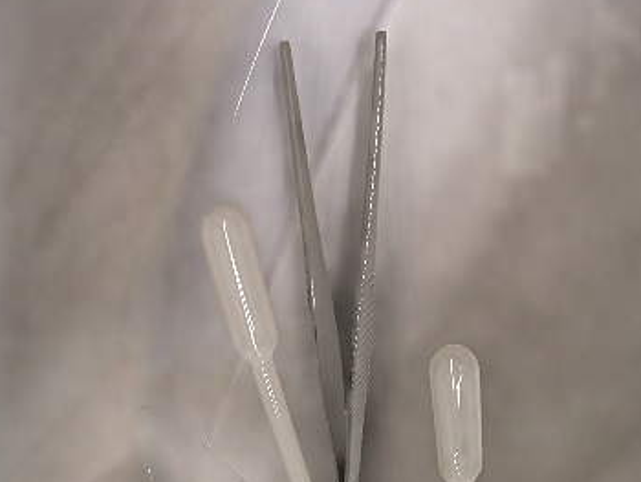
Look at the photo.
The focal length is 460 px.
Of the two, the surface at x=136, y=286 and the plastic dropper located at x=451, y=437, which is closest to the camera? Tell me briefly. The plastic dropper located at x=451, y=437 is closer.
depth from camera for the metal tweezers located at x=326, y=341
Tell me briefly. The metal tweezers located at x=326, y=341 sits about 102 mm away.
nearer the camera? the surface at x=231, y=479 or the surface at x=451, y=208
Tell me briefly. The surface at x=451, y=208 is nearer the lens.
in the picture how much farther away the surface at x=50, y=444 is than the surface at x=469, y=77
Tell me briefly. Approximately 36 mm.
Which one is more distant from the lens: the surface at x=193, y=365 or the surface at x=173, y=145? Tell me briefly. Probably the surface at x=193, y=365.
